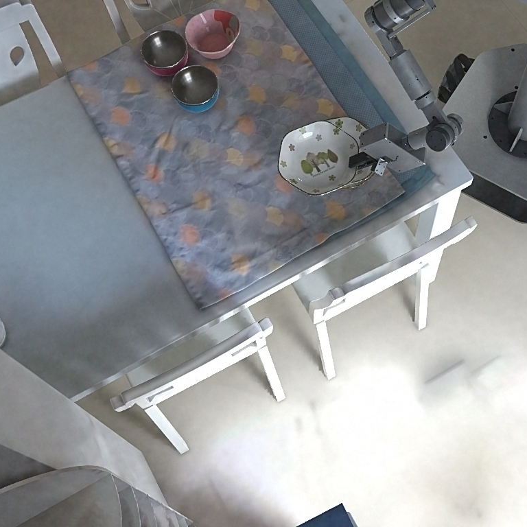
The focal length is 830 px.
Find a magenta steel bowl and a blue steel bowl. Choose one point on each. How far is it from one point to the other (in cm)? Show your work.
Magenta steel bowl: pixel (156, 53), depth ≈ 224.3 cm
Blue steel bowl: pixel (202, 95), depth ≈ 220.1 cm
Offset across the image ≈ 17.9 cm
Depth offset = 224.3 - 220.1 = 4.2 cm
Distance = √(offset across the image² + depth offset²) = √(17.9² + 4.2²) = 18.4 cm
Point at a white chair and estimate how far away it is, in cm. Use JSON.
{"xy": [338, 280], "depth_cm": 234.3}
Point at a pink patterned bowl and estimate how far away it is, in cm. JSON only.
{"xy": [208, 39], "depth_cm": 226.9}
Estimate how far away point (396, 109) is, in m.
2.19
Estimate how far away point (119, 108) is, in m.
2.20
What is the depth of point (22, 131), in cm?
218.3
